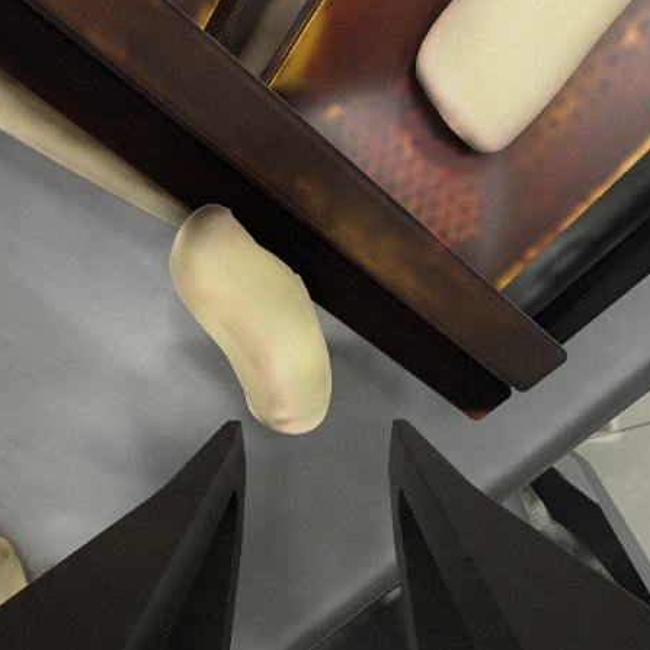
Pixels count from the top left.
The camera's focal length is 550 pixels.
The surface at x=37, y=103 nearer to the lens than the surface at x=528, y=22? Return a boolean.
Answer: False
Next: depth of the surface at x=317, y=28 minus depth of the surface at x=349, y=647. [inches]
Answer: -18.5 inches
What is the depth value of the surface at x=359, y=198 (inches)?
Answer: 6.3 inches
